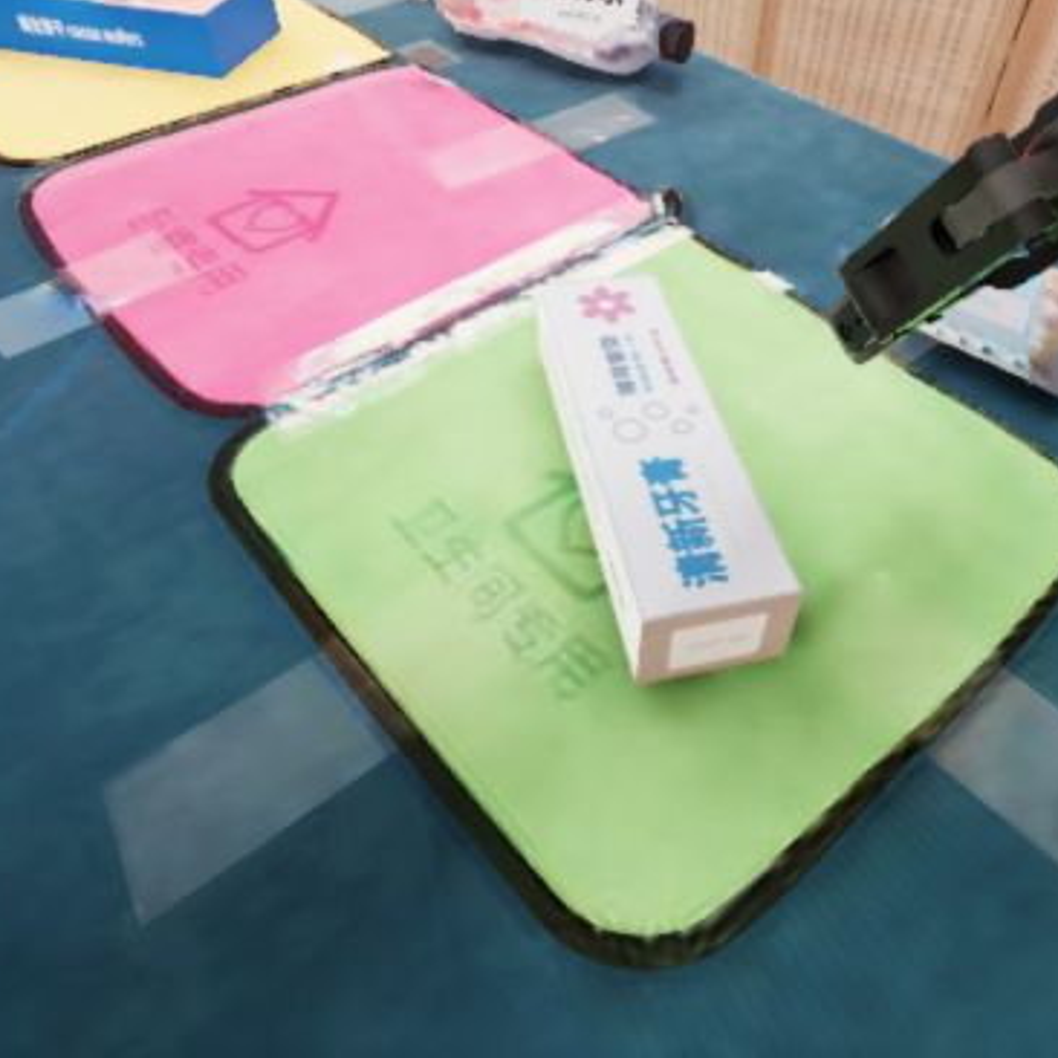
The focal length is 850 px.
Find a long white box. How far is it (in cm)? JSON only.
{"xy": [622, 339], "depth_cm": 36.9}
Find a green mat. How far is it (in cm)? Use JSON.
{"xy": [674, 825], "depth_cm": 27.2}
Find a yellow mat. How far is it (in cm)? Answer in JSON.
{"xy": [108, 102], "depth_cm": 59.3}
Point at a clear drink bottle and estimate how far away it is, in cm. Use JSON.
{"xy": [553, 7], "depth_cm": 62.2}
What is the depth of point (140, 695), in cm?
30.0
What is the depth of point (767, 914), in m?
0.26
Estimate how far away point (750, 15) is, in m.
1.30
